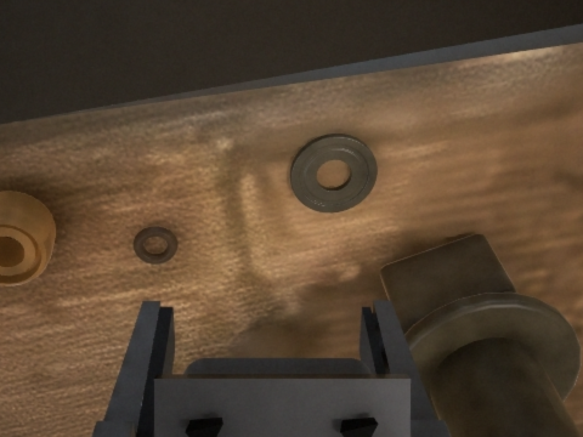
Estimate depth: the dark ring located at (170, 242). I need it in centimeters.
=> 26.8
So how far is the yellow-brown short cylinder located at (22, 216) from the dark ring located at (170, 242)? I need it in centimeters.
=> 4.8
Say how far pixel (372, 323) is from the dark washer located at (338, 143). I need it in centimeters.
=> 8.6
From where this photo was taken, how far away is the yellow-brown short cylinder located at (22, 216)? I need it in centimeters.
=> 24.4
Camera-to-dark washer located at (338, 143) range? I need it in centimeters.
=> 25.8
